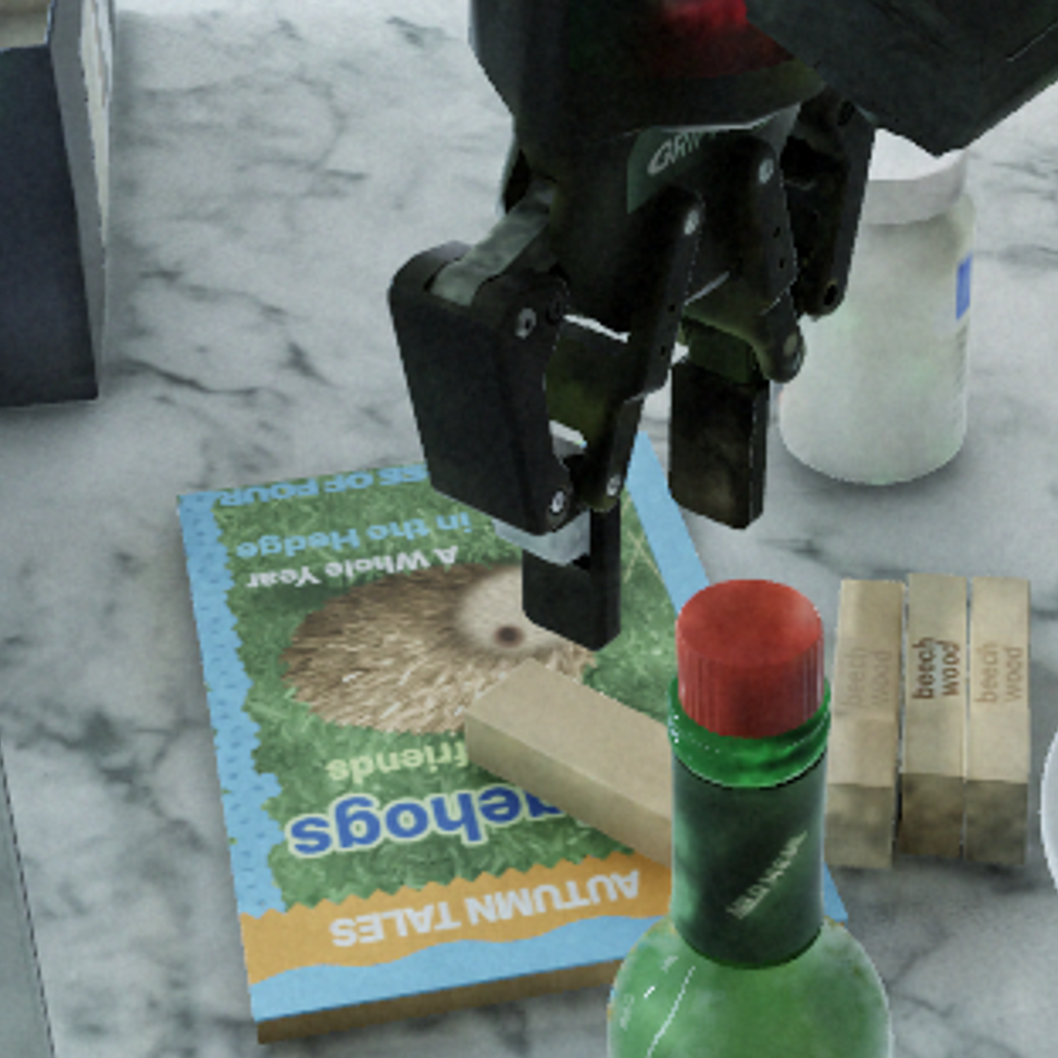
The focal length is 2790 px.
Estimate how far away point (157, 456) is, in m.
0.791
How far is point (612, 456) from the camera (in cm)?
55.5
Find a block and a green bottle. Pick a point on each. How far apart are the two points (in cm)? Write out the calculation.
Block: pixel (612, 768), depth ≈ 63.5 cm
Green bottle: pixel (703, 998), depth ≈ 46.0 cm
Difference across the image ≈ 1.2 cm
Depth difference = 63.5 - 46.0 = 17.5 cm
Total distance = √(difference across the image² + depth difference²) = √(1.2² + 17.5²) = 17.5 cm
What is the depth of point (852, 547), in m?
0.744
